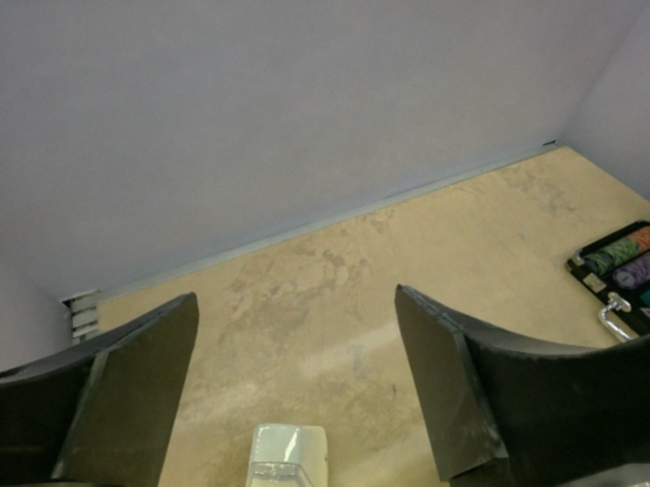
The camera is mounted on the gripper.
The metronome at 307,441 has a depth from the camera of 29.4 cm.
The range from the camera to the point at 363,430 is 45.9 cm.
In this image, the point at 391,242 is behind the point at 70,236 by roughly 16.2 cm.
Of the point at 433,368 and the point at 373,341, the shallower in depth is the point at 433,368.
